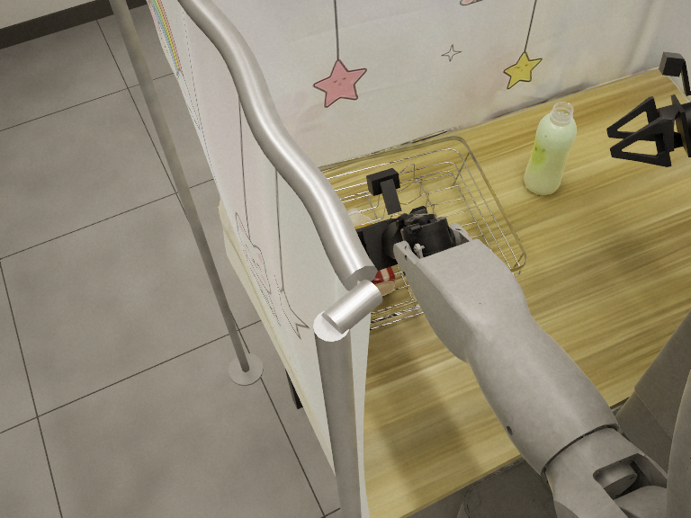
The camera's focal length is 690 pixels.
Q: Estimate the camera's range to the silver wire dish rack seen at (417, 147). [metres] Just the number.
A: 1.29
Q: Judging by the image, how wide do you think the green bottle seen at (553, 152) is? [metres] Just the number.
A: 0.07
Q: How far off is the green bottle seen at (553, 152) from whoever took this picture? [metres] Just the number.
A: 1.25
